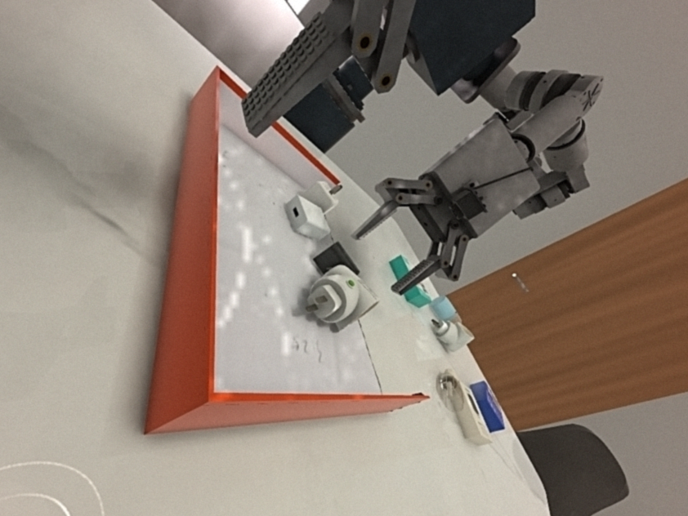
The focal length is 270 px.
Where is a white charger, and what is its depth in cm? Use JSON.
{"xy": [306, 215], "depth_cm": 30.6}
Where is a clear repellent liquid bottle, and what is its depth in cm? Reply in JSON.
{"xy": [453, 404], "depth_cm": 38.7}
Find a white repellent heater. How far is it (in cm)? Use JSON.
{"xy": [451, 335], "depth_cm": 54.4}
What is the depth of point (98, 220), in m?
0.15
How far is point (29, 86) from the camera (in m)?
0.16
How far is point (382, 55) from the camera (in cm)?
11.3
